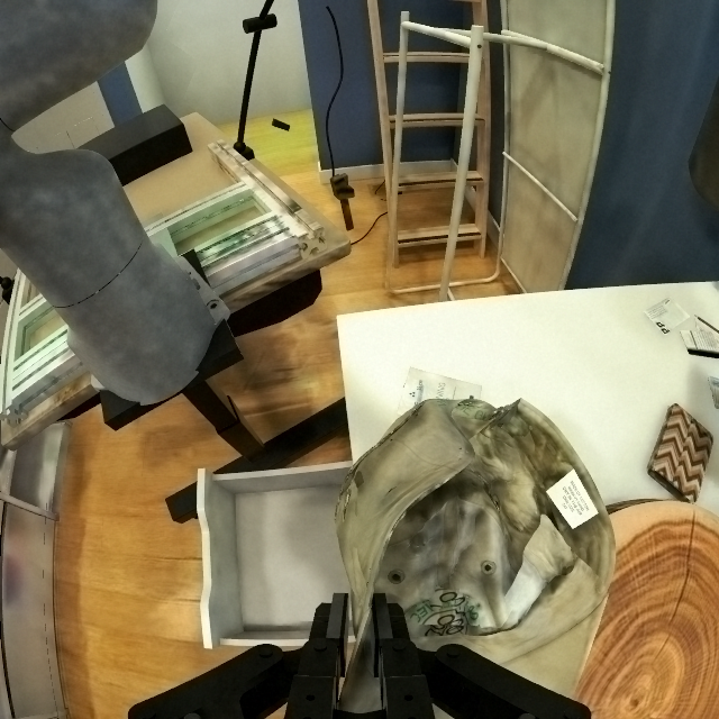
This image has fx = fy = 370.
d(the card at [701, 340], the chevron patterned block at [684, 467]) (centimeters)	23.6
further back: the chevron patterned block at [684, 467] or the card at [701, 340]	card
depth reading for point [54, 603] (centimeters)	79.9
